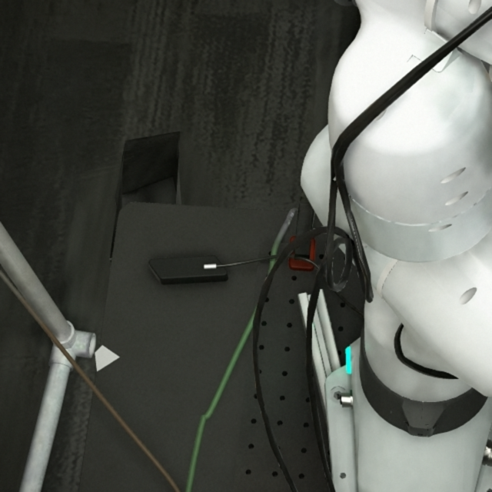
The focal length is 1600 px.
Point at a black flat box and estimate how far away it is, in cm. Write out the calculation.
Location: (188, 274)
Endpoints: (152, 272), (225, 268)
Size in pixels = √((225 - 152)² + (272 - 268)²) = 73 px
Physical size ≈ 7.4 cm
Distance from the camera = focal length · physical size / size in pixels = 1600 · 7.4 / 73 = 162.2 cm
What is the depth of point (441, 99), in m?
0.92
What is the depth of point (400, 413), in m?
1.37
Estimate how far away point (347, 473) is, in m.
1.47
